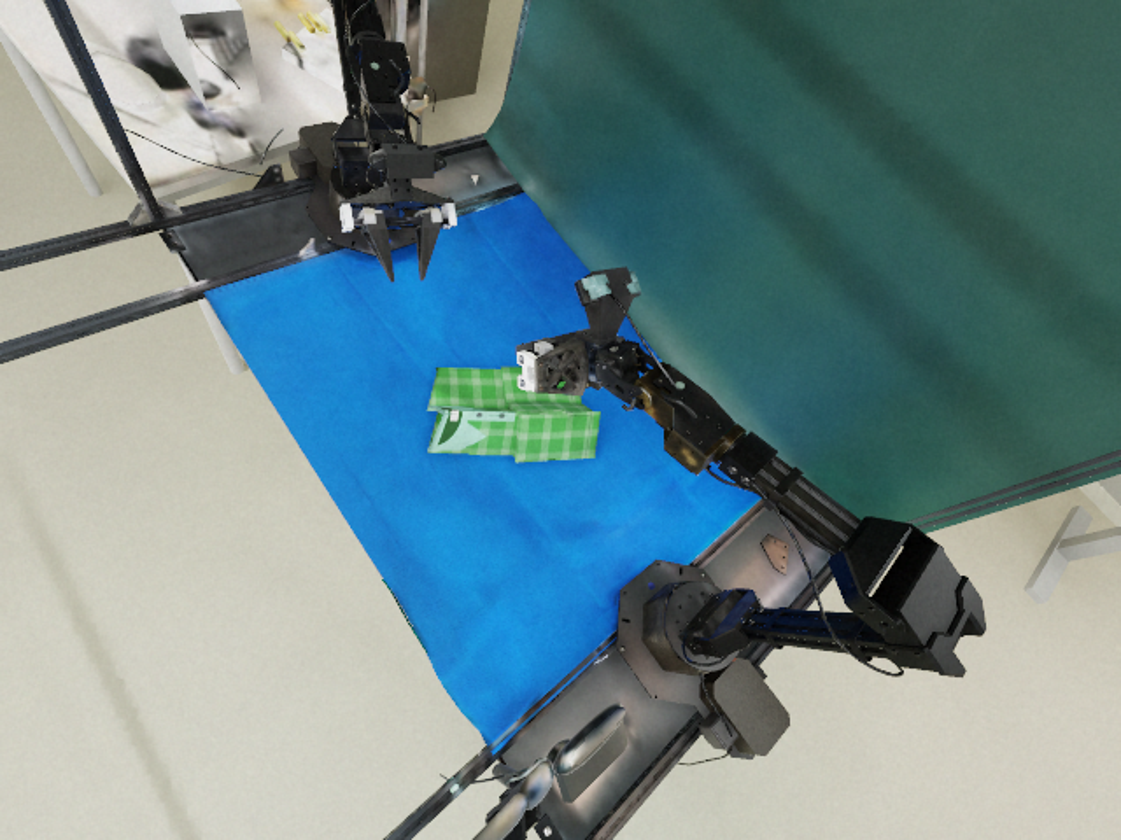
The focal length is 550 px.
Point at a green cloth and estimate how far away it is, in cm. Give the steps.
Location: (517, 413)
Edge pixels: (437, 413), (600, 413)
Size in the image = 600 - 437 = 163 px
Real size ≈ 27.6 cm
Distance = focal length * real size / size in the image = 550 * 27.6 / 163 = 93.1 cm
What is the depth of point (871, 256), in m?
0.774
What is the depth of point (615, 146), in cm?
103.0
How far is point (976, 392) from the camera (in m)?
0.749
